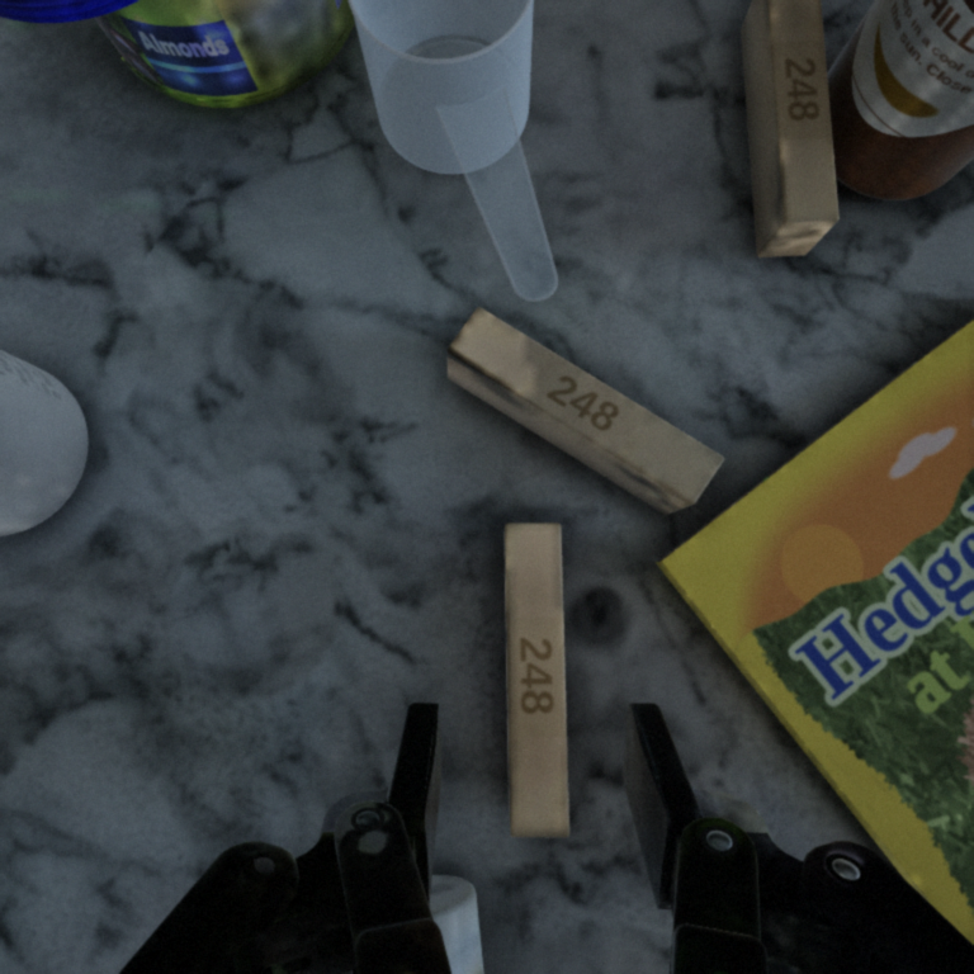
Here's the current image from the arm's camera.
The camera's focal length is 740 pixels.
<question>If I want the fingers aimed exactly at the block at (778,43), how do I shift them without going forward? A rough figure will do.</question>
<answer>0.07 meters to the right and 0.16 meters up</answer>
<question>left/right + up/down from the gripper axis to the small clear cup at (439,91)
A rough figure will do.</question>
<answer>0.02 meters to the left and 0.14 meters up</answer>
<question>In this wrist-cam shot, is the surface at (284,803) on the left or the right side of the fingers?</question>
<answer>Left</answer>
<question>Could you tell me the side and height adjustment to line the gripper up with the surface at (624,74)? A rough figure will do.</question>
<answer>0.03 meters to the right and 0.16 meters up</answer>
<question>Vertically, in the tool's frame, how far is it from the tool tip's line to the surface at (284,803)? A rough figure will do.</question>
<answer>0.04 meters down</answer>
<question>How much more forward travel do the fingers need to be level with the block at (778,43)? A rough figure will do.</question>
<answer>0.08 meters</answer>
<question>Please estimate how far the small clear cup lies ahead of the gripper tips along its pointing axis. A rough figure will do.</question>
<answer>0.06 meters</answer>
